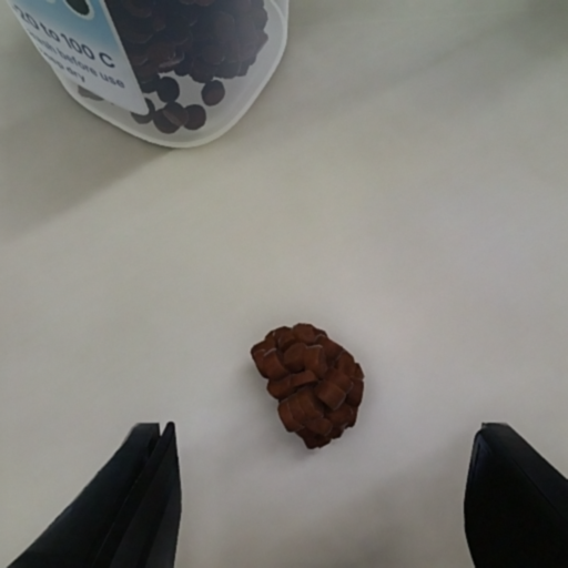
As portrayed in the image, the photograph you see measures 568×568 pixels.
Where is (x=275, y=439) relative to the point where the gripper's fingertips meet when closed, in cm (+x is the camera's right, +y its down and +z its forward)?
(-0.9, 0.6, 4.1)

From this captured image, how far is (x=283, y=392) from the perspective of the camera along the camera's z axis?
0.14m

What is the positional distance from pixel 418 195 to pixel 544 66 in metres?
0.06

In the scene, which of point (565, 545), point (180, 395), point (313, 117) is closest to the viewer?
point (565, 545)

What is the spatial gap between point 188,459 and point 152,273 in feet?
0.17

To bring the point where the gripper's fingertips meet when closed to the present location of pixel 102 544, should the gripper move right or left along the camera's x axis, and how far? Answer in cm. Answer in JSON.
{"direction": "left", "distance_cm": 3.1}

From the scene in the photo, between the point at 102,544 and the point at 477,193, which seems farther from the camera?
the point at 477,193

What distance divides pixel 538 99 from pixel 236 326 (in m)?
0.11

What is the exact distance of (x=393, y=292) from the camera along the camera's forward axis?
166 mm

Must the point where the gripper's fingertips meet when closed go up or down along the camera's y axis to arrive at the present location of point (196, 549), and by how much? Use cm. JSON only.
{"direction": "down", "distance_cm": 3.1}

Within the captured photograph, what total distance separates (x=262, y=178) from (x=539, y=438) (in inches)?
4.02

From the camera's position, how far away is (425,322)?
0.16 metres

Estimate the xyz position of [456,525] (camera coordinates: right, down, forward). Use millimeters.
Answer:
(43, 59, 150)

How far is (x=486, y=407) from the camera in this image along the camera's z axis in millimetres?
157

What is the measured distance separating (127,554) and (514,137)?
154 millimetres

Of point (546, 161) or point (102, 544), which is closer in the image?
point (102, 544)

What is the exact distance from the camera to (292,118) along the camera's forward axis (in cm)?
18.1

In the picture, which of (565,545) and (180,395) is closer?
(565,545)

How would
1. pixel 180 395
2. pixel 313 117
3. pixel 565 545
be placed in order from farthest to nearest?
pixel 313 117, pixel 180 395, pixel 565 545

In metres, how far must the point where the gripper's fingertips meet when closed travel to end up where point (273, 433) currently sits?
0.04

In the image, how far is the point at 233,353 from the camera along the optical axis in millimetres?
161

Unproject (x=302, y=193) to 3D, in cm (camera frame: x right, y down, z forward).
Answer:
(0.5, -2.6, 17.4)

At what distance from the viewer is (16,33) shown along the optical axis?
18.9cm

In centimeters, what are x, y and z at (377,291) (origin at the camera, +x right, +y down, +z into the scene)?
(2.6, 0.2, 16.6)

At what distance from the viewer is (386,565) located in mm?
147

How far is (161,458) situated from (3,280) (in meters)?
0.09

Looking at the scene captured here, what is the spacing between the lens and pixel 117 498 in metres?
0.09
